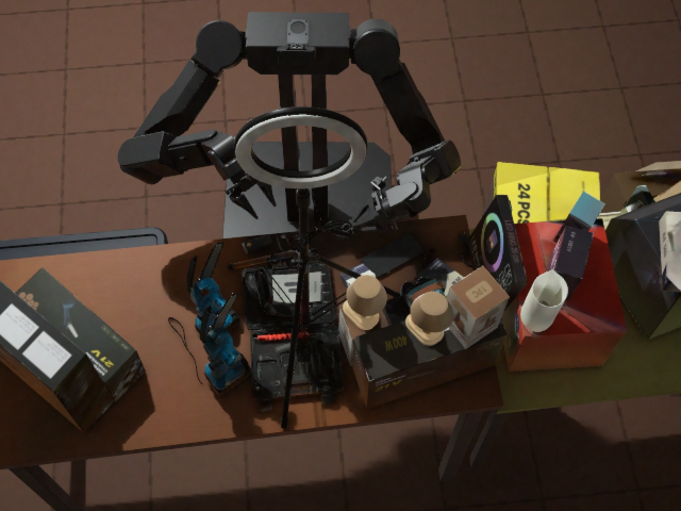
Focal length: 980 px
The distance from the camera to the chainsaw carton at (35, 339) is 2.29 m.
From where the picture was taken, the white cup at (548, 287) is about 2.45 m away.
The photo places the table lamp at (368, 308) at a depth of 2.35 m.
